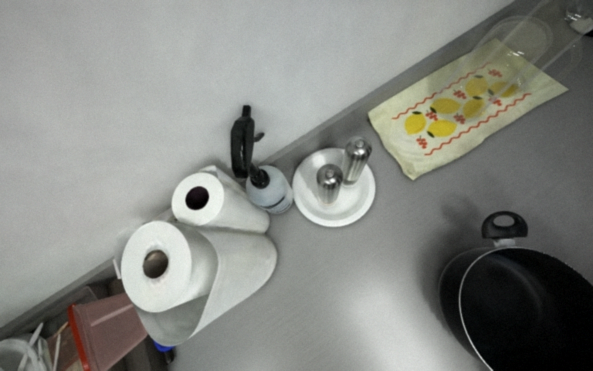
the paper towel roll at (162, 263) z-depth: 339 millimetres
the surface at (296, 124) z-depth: 477 millimetres
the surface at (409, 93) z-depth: 613 millimetres
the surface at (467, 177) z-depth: 544 millimetres
